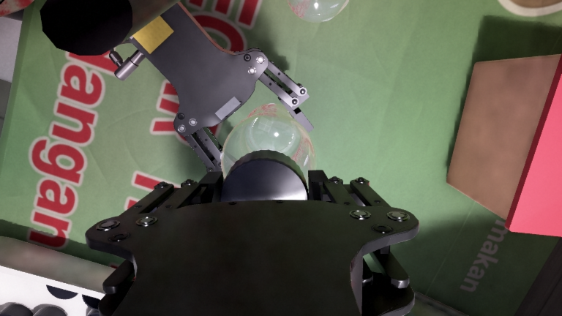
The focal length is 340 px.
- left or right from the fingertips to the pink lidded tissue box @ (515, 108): right
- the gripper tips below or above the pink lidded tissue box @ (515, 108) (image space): below
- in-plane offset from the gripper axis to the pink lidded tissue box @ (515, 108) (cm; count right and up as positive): 20.8, 2.6
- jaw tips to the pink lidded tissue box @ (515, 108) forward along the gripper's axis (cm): 13.4
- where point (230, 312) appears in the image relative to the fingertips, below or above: below
